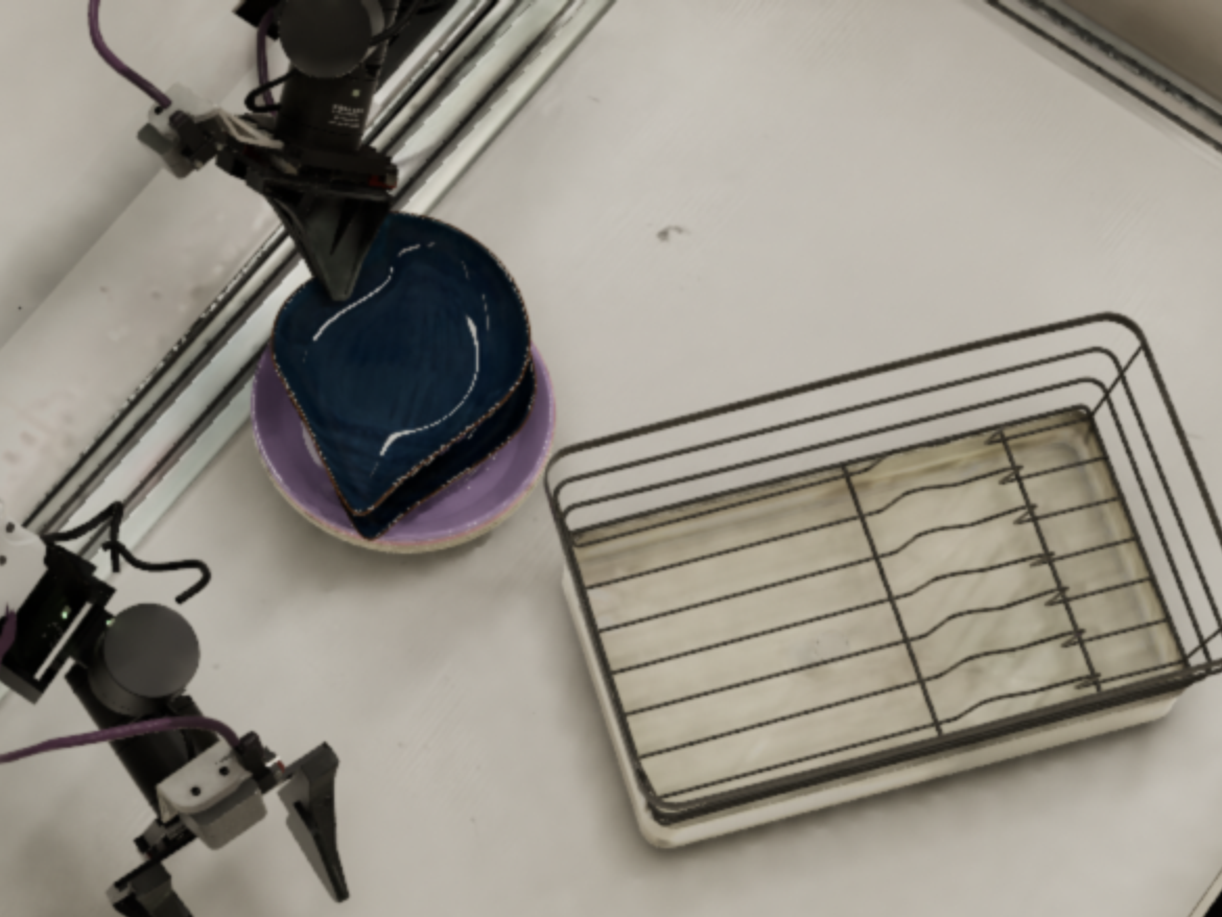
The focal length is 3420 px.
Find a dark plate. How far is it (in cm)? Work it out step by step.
Pixel: (452, 331)
Edges: (305, 422), (503, 263)
Size in pixels = √((503 − 305)² + (422 − 263)²) = 254 px
Real size ≈ 16.9 cm
Distance = focal length × real size / size in pixels = 3420 × 16.9 / 254 = 227.6 cm
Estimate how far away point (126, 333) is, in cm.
232.4
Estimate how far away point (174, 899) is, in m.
2.02
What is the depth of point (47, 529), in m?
2.29
